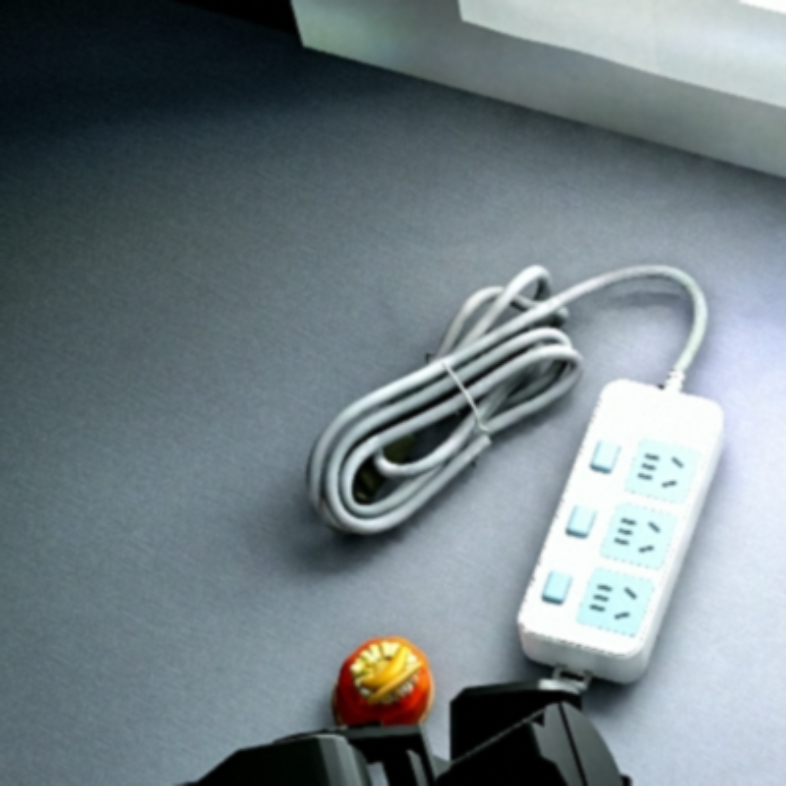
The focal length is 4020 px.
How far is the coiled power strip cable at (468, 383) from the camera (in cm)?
231.0
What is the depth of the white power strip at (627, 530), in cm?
217.4
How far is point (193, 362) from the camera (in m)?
2.27
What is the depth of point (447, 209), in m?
2.32
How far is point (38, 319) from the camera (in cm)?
229.6
